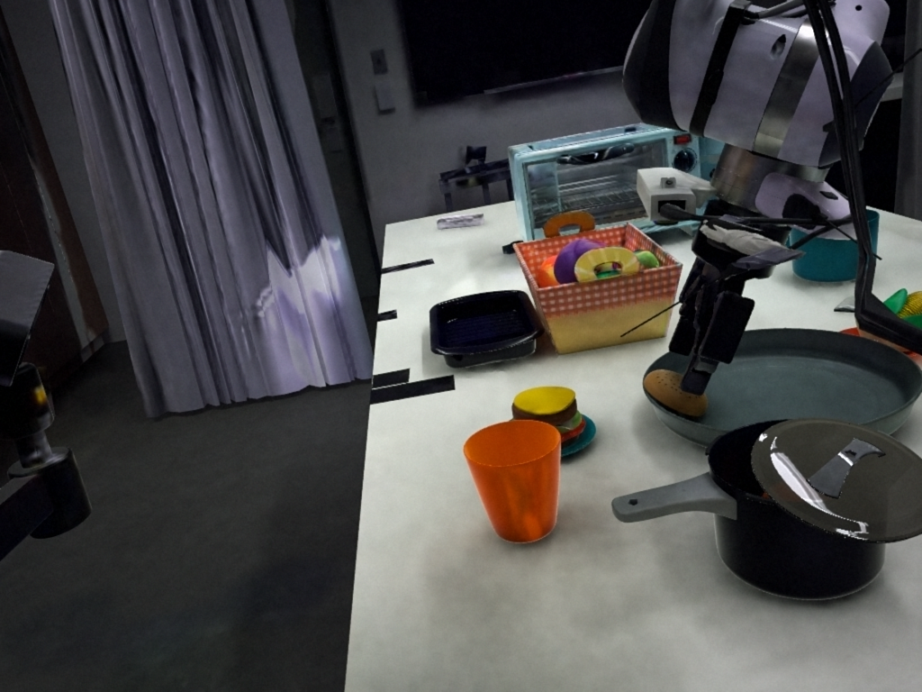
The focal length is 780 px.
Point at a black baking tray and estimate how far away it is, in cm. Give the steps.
Pixel: (490, 337)
Endpoints: (430, 337), (539, 318)
Size in the image = √((539 − 430)² + (337 − 318)²) = 111 px
Physical size ≈ 14.8 cm
Distance from the camera = focal length × physical size / size in the image = 780 × 14.8 / 111 = 104.0 cm
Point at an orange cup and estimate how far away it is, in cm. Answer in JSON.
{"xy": [521, 468], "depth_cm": 58.4}
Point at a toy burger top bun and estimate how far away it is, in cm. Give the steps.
Pixel: (655, 380)
Endpoints: (649, 373), (705, 411)
Size in the image = √((705 − 649)² + (411 − 373)²) = 68 px
Physical size ≈ 6.4 cm
Distance from the camera = focal length × physical size / size in the image = 780 × 6.4 / 68 = 73.4 cm
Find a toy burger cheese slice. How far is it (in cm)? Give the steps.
Pixel: (541, 400)
Endpoints: (513, 400), (573, 400)
Size in the image = 573 − 513 = 60 px
Physical size ≈ 6.1 cm
Distance from the camera = focal length × physical size / size in the image = 780 × 6.1 / 60 = 79.3 cm
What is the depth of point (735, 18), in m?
0.534
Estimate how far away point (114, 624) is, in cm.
188.2
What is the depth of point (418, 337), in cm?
115.7
